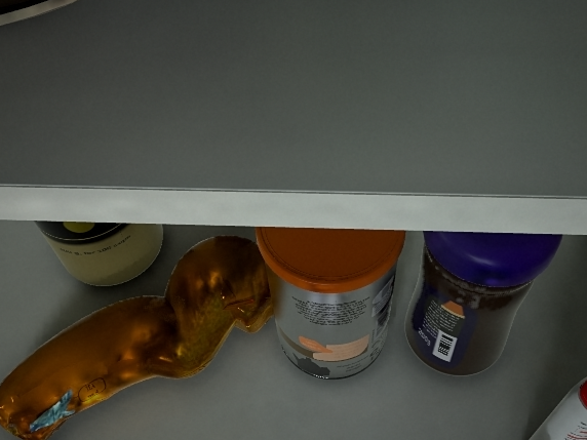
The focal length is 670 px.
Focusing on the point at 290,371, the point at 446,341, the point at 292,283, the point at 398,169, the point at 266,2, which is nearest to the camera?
the point at 398,169

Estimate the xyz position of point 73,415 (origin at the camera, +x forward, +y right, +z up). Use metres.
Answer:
(0.424, -0.139, -0.124)

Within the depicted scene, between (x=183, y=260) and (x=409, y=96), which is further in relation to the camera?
(x=183, y=260)

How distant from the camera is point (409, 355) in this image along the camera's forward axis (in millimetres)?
434

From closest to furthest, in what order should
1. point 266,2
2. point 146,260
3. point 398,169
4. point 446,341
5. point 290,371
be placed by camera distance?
point 398,169
point 266,2
point 446,341
point 290,371
point 146,260

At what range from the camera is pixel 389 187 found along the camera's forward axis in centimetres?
18.8

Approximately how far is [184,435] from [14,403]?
0.331 feet

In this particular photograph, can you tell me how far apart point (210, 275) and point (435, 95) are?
0.24m

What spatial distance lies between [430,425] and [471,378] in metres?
0.04

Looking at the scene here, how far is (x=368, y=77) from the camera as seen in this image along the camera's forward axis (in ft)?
0.69

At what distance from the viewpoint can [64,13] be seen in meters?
0.24

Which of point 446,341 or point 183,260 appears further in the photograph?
point 183,260

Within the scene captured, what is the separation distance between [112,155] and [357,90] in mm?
77

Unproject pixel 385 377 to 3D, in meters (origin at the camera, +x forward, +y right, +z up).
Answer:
(0.427, 0.058, -0.100)

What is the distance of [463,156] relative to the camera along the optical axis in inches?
7.57

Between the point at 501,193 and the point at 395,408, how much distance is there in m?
0.26

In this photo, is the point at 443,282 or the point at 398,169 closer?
the point at 398,169

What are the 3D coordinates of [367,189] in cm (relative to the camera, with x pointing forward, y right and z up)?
(18.8, 2.1, 0.9)

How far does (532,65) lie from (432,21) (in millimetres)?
36

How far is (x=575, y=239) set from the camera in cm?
47.5

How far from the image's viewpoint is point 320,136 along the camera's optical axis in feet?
0.65

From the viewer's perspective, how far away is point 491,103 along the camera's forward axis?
0.20m

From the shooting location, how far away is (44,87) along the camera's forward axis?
217 millimetres
